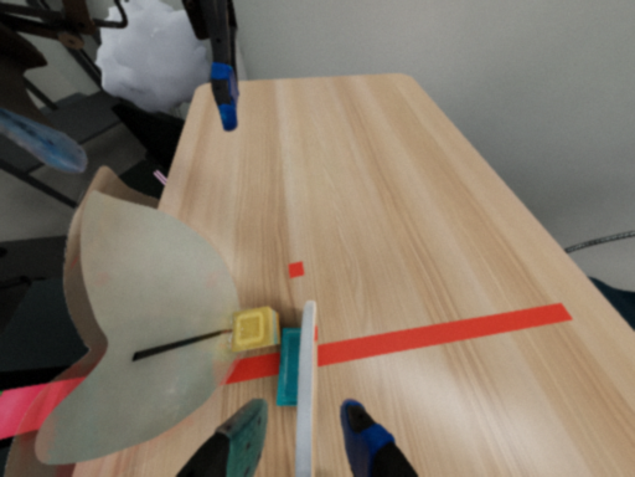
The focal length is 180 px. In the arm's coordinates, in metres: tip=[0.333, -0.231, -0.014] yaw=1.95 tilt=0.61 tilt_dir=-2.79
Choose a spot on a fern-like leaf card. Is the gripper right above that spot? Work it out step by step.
Fern-like leaf card: at (293, 362)
Going straight down, the gripper lands at: (307, 382)
Error right in the image ~ -0.016 m
Error up in the image ~ 0.006 m
Image right, in the arm's axes = (cos(yaw), sin(yaw)) = (cos(1.95), sin(1.95)) = (-0.370, 0.929)
Image up, in the arm's axes = (-sin(yaw), cos(yaw)) = (-0.929, -0.370)
Move = error right * image right + error up * image up = -0.016 * (-0.370, 0.929) + 0.006 * (-0.929, -0.370) = (0.000, -0.017) m
Goal = tip + move = (0.333, -0.231) + (0.000, -0.017) = (0.333, -0.248) m
Distance to move = sqrt(0.000**2 + (-0.017)**2) = 0.017 m
Lined up (within 0.02 m)? 0.017 < 0.02, so yes
